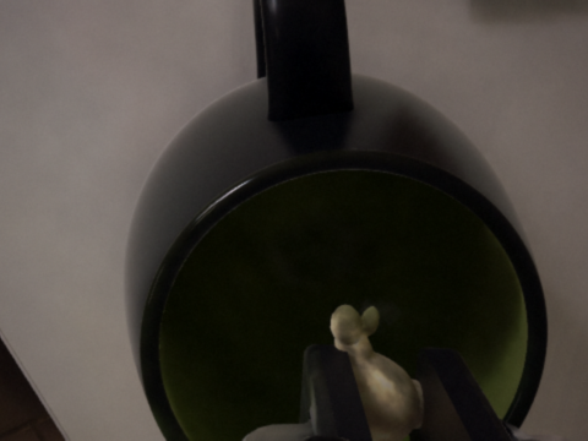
How far back from pixel (371, 168) is pixel (43, 179) along the optical axis?
Options: 10.6 cm | 7.3 cm

10.6 cm

what is distance of pixel (214, 150) to the camera
Options: 12.5 cm | 7.7 cm | 20.3 cm | 4.8 cm

20.3 cm

Please tell me the depth of pixel (238, 315) as seen from the camera.
Options: 28.7 cm | 4.6 cm | 8.5 cm | 15.6 cm

28.7 cm

Work out how far pixel (376, 216) is from pixel (371, 168).
Options: 6.7 cm | 17.2 cm | 27.4 cm | 10.7 cm

10.7 cm

